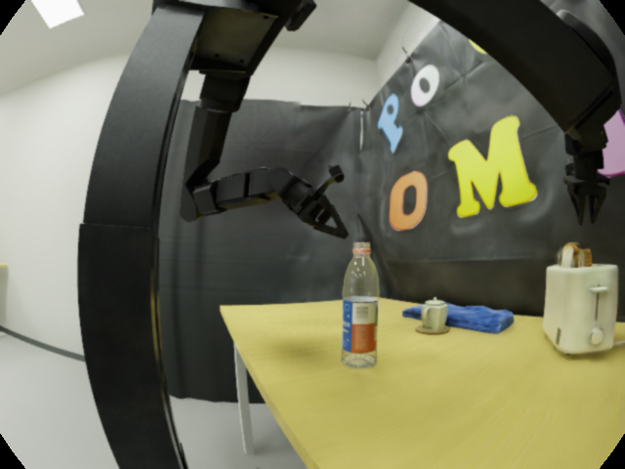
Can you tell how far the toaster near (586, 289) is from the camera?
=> about 24.3 cm
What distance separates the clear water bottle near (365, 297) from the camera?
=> about 39.1 cm
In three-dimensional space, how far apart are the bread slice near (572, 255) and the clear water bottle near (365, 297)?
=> about 45.2 cm
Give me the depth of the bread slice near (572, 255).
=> about 32.3 cm
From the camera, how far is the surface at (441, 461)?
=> about 14.4 cm
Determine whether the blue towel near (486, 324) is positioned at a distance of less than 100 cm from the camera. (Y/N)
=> Y
